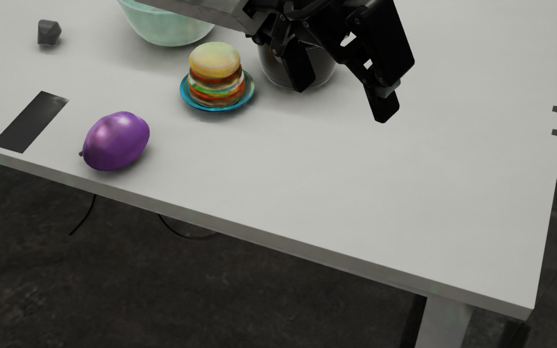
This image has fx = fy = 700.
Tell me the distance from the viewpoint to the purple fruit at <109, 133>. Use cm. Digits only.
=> 78.9
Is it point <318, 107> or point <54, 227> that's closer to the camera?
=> point <318, 107>
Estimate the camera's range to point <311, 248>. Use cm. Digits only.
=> 75.5
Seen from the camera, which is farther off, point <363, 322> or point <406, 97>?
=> point <363, 322>
